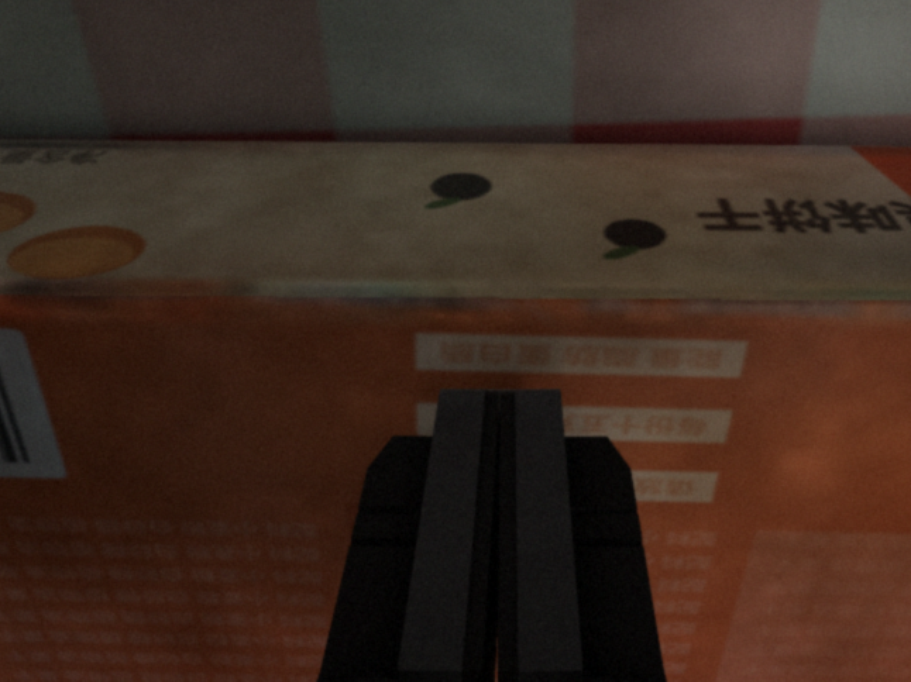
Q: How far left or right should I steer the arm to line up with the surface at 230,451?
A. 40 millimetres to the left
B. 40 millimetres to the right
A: A. 40 millimetres to the left
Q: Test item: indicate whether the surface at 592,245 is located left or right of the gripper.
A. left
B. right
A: B. right
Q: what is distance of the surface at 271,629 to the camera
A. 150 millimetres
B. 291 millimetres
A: A. 150 millimetres
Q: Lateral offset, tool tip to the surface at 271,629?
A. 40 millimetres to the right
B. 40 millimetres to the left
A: B. 40 millimetres to the left
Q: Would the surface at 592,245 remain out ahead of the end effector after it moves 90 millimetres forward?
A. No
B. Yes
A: A. No
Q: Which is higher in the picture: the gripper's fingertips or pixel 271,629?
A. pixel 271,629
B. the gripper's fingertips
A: B. the gripper's fingertips
